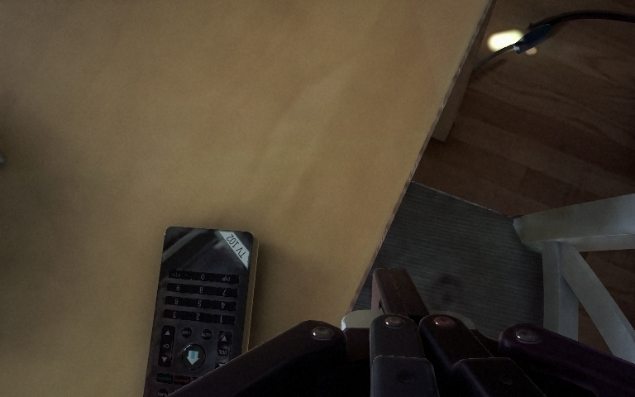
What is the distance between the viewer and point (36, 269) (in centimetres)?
32.9

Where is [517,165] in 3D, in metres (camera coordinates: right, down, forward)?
(0.410, -0.067, 1.019)

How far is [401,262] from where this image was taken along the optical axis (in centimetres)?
55.0

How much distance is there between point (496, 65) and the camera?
3.484 feet

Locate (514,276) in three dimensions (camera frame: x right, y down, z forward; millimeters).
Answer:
(210, 83, 528)

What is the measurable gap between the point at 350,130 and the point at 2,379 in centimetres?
27.4

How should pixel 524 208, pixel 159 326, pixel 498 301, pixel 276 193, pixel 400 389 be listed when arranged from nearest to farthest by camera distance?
pixel 400 389 < pixel 159 326 < pixel 276 193 < pixel 498 301 < pixel 524 208

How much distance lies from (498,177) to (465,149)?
0.290 ft

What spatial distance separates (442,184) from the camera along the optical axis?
3.396 ft

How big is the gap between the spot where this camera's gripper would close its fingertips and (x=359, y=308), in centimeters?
38.8

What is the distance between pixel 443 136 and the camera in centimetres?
101.9

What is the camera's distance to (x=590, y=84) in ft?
3.36

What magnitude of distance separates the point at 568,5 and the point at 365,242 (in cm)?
101.5

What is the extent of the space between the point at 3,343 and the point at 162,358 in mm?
126

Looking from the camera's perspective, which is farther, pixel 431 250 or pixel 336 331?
pixel 431 250

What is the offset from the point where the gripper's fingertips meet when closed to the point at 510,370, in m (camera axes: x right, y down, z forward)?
(0.013, 0.000, -0.073)

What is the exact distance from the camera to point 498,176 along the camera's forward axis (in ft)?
3.35

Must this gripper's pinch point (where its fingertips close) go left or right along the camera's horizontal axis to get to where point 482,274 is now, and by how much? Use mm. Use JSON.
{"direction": "right", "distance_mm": 155}

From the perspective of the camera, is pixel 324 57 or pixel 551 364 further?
pixel 324 57

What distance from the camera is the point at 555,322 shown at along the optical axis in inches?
18.49

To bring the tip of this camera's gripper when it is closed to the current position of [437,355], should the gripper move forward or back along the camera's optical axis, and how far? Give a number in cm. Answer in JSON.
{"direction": "back", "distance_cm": 5.8}

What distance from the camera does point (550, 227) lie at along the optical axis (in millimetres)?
481

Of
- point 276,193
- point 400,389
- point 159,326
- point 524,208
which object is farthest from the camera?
point 524,208

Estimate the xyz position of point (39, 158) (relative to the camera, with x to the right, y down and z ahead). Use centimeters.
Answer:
(-19.2, -2.8, 34.3)

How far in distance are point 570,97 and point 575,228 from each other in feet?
2.30

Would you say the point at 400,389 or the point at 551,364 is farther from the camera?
the point at 551,364

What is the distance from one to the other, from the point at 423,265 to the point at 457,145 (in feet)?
1.82
